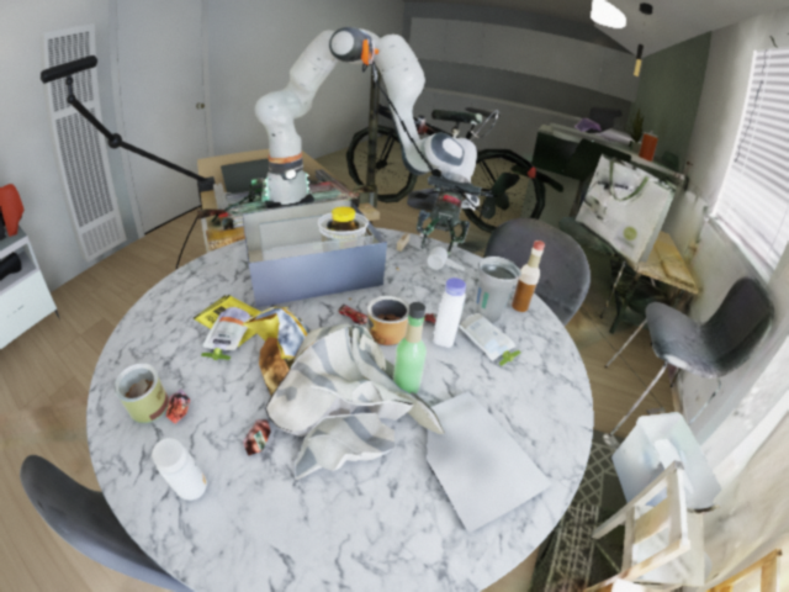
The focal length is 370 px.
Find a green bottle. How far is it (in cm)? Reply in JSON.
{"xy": [413, 348], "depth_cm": 56.6}
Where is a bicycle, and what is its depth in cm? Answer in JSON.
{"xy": [499, 197], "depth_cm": 269.9}
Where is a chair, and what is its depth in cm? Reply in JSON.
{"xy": [683, 339], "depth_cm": 125.7}
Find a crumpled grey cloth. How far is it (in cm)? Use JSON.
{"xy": [318, 396], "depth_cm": 54.0}
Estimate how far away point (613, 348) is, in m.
1.888
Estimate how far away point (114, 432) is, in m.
0.479
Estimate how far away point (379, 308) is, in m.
0.767
